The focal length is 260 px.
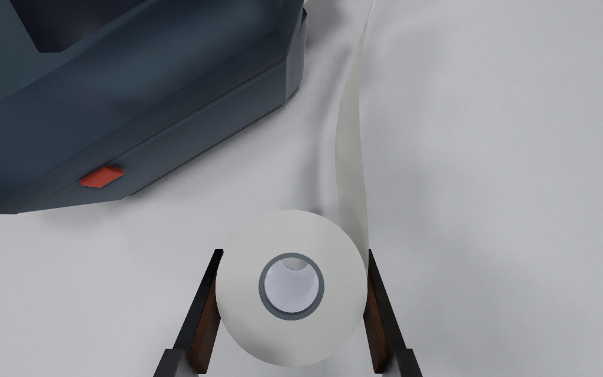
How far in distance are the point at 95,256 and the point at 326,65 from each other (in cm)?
27.5

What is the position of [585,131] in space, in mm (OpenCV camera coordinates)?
(274, -55, 251)

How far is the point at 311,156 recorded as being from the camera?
24.2 cm

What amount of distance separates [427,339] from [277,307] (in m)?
0.188

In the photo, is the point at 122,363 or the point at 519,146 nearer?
the point at 122,363

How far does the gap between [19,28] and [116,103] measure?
0.039 m

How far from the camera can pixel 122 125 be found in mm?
131

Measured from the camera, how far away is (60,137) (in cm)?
12.1

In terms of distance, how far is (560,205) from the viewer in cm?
24.2

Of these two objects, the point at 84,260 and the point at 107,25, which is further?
the point at 84,260

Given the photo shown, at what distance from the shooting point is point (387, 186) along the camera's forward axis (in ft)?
0.790

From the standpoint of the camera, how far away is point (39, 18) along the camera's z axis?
4.03 inches

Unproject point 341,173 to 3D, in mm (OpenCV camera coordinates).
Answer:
(26, -10, 169)

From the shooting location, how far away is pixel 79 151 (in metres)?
0.130

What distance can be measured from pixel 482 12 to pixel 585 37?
0.107 m

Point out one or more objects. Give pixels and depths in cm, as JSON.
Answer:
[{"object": "large white label roll", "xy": [295, 318], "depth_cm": 10.5}]

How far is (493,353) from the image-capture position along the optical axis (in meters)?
0.227
